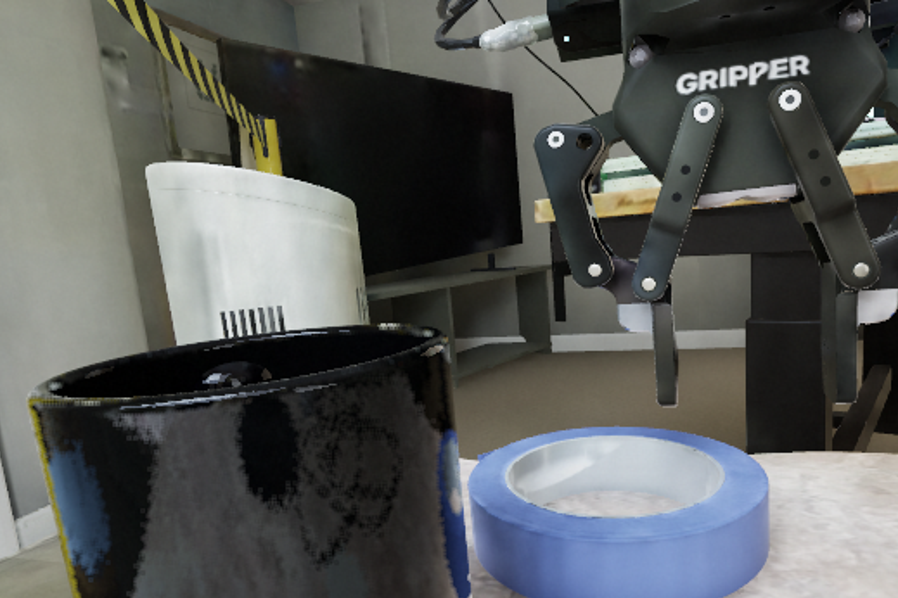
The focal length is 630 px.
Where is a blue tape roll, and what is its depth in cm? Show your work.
Position in the image: (594, 578)
Opposite edges: (471, 521), (769, 521)
Span in pixels = 769 - 471 = 298 px
Physical span ≈ 9.8 cm
Distance = focal length * physical span / span in pixels = 630 * 9.8 / 298 = 20.7 cm
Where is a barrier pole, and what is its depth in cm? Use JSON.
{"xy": [147, 21], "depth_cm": 78.9}
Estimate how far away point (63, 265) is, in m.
1.693
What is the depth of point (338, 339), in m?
0.170
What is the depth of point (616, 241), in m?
0.803
